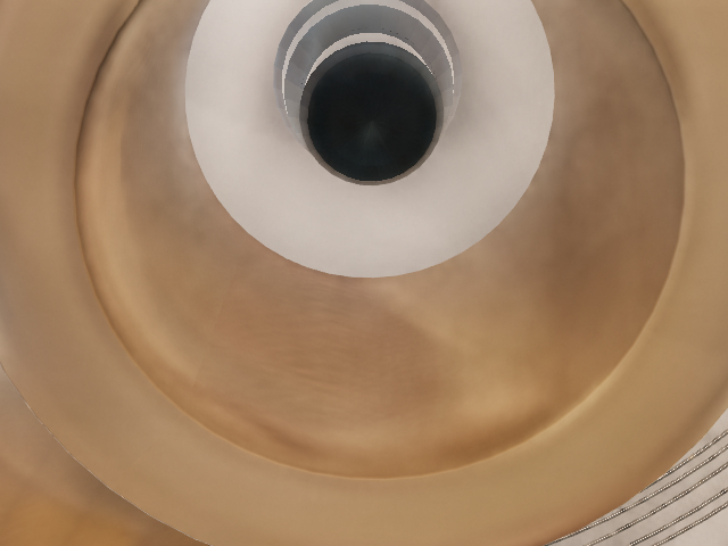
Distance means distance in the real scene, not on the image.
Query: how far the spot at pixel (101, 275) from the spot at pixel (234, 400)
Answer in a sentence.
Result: I'd say 1.6 cm.
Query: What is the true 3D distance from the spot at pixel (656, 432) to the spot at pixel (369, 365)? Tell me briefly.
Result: Just about 3.1 cm.
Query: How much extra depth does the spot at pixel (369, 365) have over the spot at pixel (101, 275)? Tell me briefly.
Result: About 2.4 cm.
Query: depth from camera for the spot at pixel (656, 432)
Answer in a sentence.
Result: The spot at pixel (656, 432) sits about 7.7 cm away.
